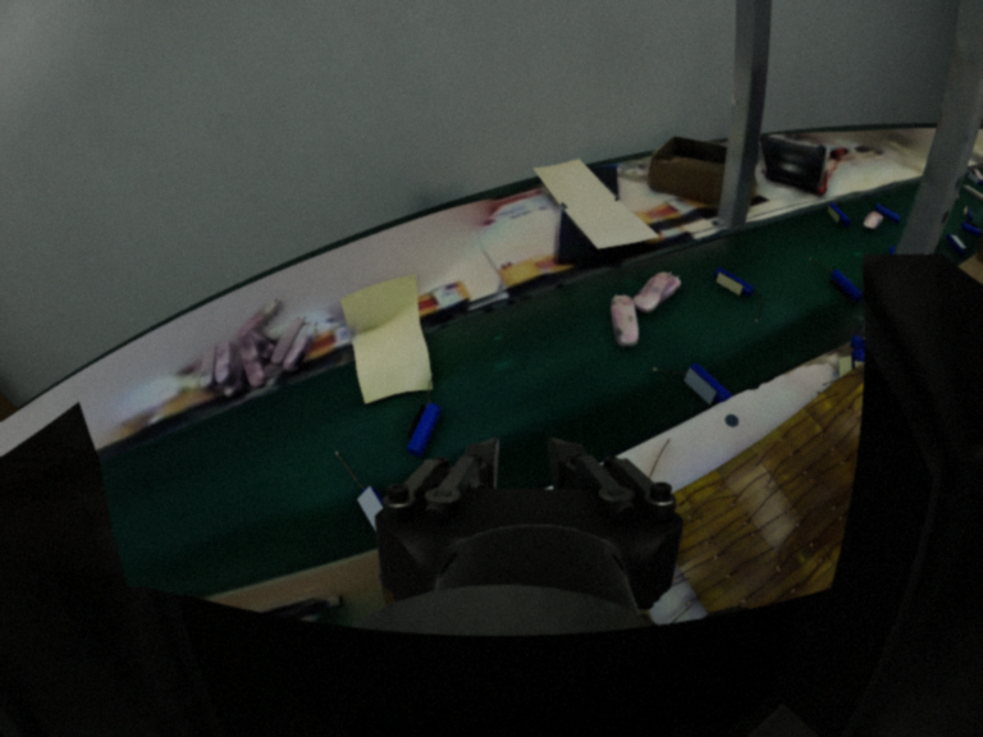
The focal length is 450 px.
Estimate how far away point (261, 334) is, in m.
0.69
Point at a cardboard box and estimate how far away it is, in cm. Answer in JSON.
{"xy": [699, 170], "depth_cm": 71.9}
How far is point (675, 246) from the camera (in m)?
0.68
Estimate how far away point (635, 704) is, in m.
0.01
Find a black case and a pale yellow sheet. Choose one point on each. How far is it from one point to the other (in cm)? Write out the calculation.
Black case: at (799, 160), depth ≈ 77.4 cm
Pale yellow sheet: at (394, 330), depth ≈ 63.4 cm
Difference across the image ≈ 92.9 cm
Depth difference = 77.4 - 63.4 = 14.0 cm
Total distance = √(difference across the image² + depth difference²) = √(92.9² + 14.0²) = 93.9 cm
